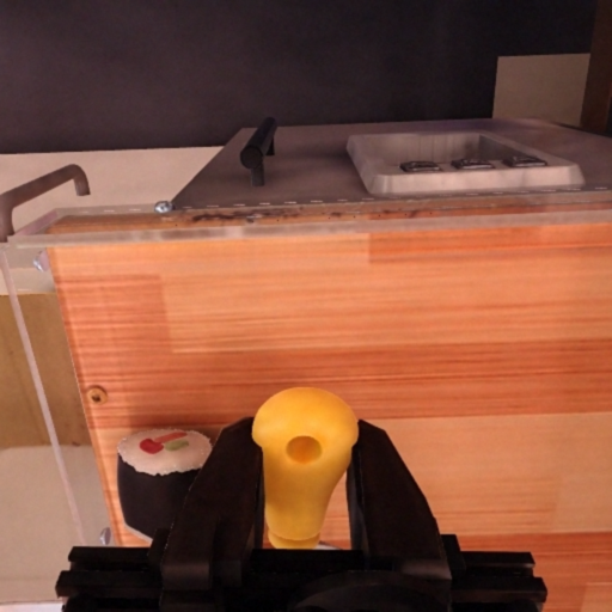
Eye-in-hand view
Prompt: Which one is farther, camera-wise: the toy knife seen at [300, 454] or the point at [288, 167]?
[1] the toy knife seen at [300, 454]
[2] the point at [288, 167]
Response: 2

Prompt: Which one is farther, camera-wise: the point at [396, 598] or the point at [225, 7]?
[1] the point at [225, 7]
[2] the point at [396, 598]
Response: 1

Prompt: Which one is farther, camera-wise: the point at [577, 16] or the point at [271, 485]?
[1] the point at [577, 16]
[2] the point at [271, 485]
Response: 1

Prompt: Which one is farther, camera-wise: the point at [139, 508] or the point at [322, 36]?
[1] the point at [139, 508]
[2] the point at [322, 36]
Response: 2

